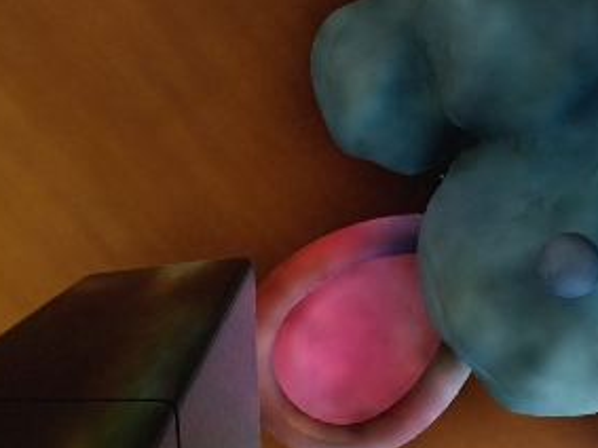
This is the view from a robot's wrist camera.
Q1. Is it the surface at (123, 282) or the surface at (265, 377) that's closer to the camera? Answer in a sentence.
A1. The surface at (123, 282) is closest.

Q2. What's the as-the-crow-flies distance from the surface at (550, 193) to the surface at (265, 377)? Tell me briefly.
A2. approx 3 cm

Q3. What's the range from the camera to the surface at (81, 341)? Tell me briefly.
A3. Depth: 6 cm.

Q4. Which one is closer to the lens, the surface at (320, 353) or the surface at (233, 273), in this image? Answer in a sentence.
A4. That's the surface at (233, 273).

Q5. What distance is the surface at (372, 233) from the camera at? Answer in a sentence.
A5. The depth is 9 cm.

